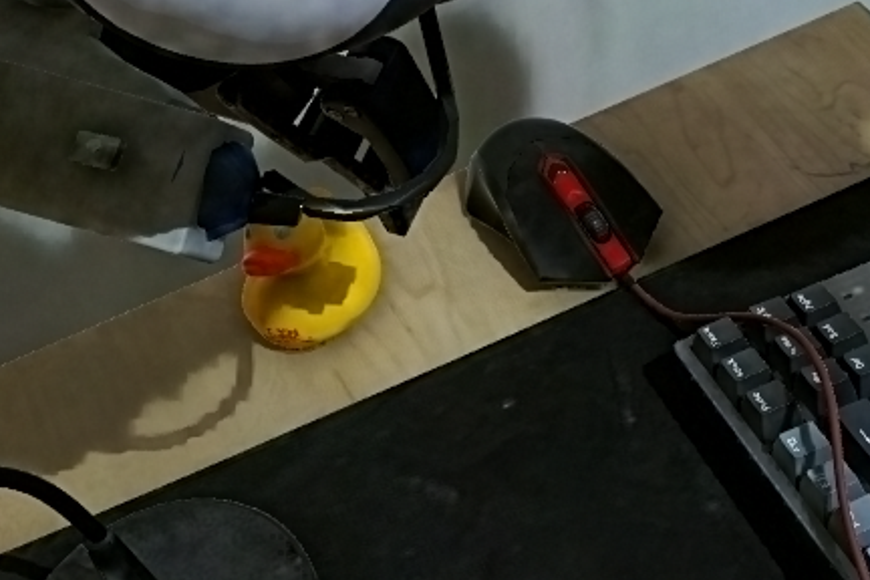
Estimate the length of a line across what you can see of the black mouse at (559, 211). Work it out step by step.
Actual size ~ 6.7 cm
Edges: (519, 253), (615, 155)
Size in the image = sqrt((615 - 519)**2 + (253 - 155)**2) = 137 px
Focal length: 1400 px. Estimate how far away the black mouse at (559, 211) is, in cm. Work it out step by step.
Depth = focal length * actual size / size in the image = 1400 * 6.7 / 137 = 68.5 cm
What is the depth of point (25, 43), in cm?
38.8
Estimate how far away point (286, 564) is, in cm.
53.7
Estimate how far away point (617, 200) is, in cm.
64.0
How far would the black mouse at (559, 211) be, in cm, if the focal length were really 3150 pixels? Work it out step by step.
Depth = focal length * actual size / size in the image = 3150 * 6.7 / 137 = 154.1 cm
